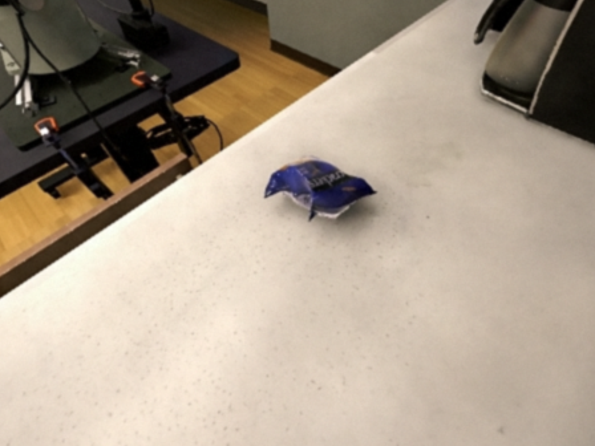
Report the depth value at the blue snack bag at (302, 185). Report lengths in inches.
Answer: 15.5 inches, roughly.
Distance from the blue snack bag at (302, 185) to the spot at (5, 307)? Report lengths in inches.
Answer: 15.8 inches
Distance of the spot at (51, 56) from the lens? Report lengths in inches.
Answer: About 20.5 inches.
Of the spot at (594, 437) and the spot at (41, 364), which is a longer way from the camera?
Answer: I think the spot at (41, 364).
